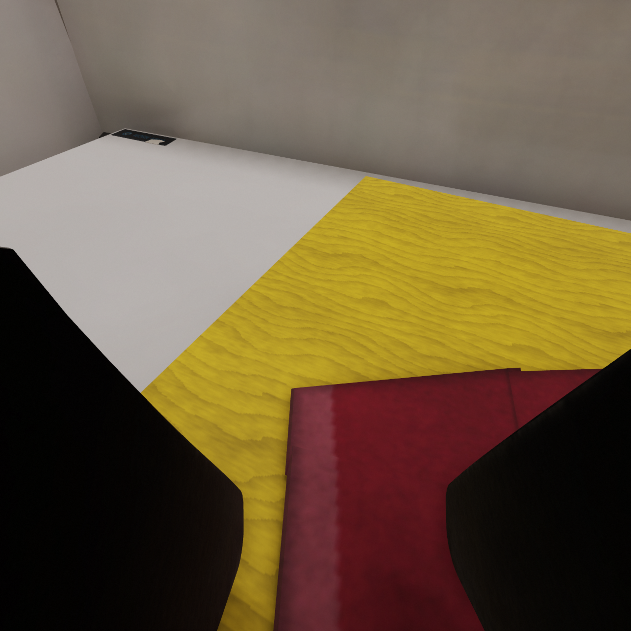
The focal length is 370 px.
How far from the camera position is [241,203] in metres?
0.414

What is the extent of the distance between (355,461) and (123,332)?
0.223 meters

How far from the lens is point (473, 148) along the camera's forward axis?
0.413 m

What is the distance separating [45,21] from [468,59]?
56.8cm

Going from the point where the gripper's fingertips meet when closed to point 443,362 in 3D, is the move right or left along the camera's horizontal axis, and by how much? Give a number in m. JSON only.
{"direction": "right", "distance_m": 0.051}

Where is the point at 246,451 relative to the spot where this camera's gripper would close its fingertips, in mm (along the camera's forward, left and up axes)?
(43, 19, -14)

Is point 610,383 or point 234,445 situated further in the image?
point 234,445

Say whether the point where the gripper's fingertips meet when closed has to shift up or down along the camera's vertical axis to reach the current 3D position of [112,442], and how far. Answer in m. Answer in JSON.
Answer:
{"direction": "up", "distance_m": 0.018}

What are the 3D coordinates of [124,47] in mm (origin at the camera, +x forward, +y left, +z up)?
(513, 266, 374)

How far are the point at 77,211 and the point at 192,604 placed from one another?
1.479 ft

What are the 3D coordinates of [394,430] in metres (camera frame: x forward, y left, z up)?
(0.114, -0.024, -0.035)

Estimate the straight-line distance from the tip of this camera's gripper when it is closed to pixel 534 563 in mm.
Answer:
40

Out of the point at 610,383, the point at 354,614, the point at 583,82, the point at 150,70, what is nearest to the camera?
the point at 610,383

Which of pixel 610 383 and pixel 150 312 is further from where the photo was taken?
pixel 150 312

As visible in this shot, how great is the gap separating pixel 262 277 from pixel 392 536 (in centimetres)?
12.0

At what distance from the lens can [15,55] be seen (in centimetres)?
49.0

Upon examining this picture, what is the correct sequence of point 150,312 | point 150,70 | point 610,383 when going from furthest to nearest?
point 150,70 → point 150,312 → point 610,383

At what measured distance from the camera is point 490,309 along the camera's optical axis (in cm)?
16.1

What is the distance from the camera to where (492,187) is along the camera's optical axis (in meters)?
0.429

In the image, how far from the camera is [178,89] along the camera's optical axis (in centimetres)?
51.8

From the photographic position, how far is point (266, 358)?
140mm

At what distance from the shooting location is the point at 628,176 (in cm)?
37.2

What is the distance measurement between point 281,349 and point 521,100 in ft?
1.283

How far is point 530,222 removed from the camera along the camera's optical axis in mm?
216

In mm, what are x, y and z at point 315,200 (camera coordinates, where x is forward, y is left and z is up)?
(420, 0, 132)

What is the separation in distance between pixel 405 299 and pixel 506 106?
0.336 meters
